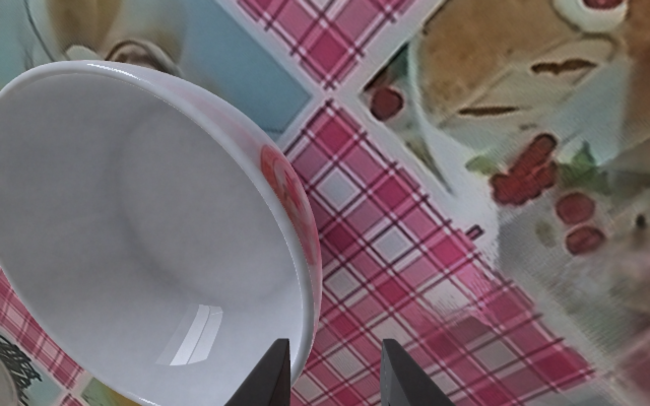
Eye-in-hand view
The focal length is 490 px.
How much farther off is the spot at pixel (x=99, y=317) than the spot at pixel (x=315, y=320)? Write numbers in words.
fifty-five millimetres
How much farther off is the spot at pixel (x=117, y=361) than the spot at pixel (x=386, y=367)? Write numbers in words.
sixty-eight millimetres
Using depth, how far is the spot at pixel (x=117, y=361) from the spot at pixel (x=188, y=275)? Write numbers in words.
thirty-nine millimetres
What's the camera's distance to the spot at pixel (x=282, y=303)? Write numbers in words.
one hundred sixty-eight millimetres
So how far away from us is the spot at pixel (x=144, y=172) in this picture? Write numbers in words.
one hundred seventy-nine millimetres
